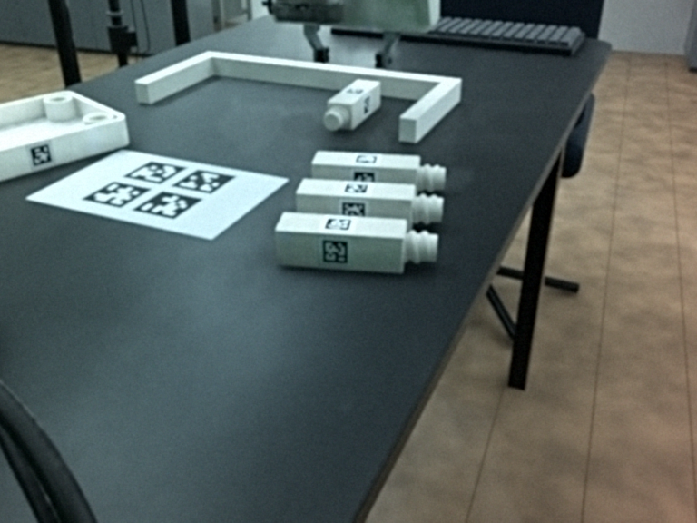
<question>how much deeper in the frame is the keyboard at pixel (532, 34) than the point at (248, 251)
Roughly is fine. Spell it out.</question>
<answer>Sixty-one centimetres.</answer>
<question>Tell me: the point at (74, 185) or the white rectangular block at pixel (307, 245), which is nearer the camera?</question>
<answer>The white rectangular block at pixel (307, 245).</answer>
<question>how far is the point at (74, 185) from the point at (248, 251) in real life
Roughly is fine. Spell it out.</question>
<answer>Twenty-three centimetres.</answer>
